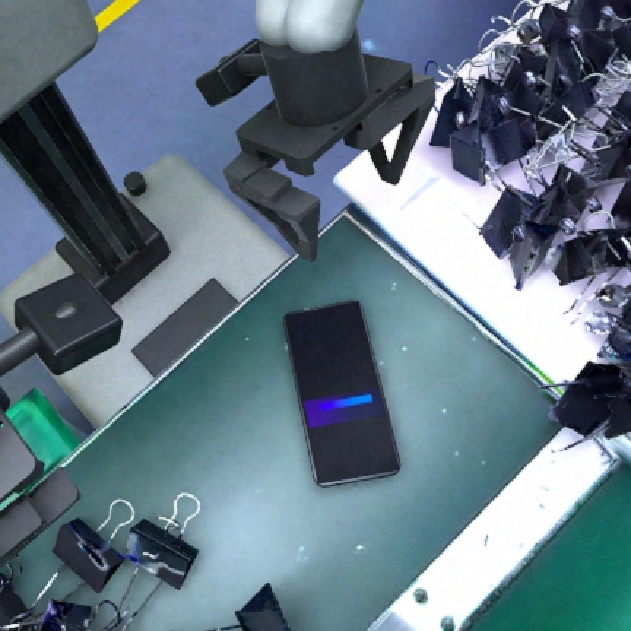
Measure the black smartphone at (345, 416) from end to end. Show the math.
Real size ≈ 14.7 cm
Edges: (323, 305), (359, 481)
Size in the image = √((359 - 323)² + (481 - 305)²) = 180 px
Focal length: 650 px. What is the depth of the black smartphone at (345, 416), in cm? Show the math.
Depth = focal length × real size / size in the image = 650 × 14.7 / 180 = 53.1 cm
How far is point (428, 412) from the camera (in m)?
0.522
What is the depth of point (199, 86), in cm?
47.0
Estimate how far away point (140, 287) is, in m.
1.203
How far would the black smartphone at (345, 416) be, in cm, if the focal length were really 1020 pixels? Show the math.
Depth = focal length × real size / size in the image = 1020 × 14.7 / 180 = 83.3 cm
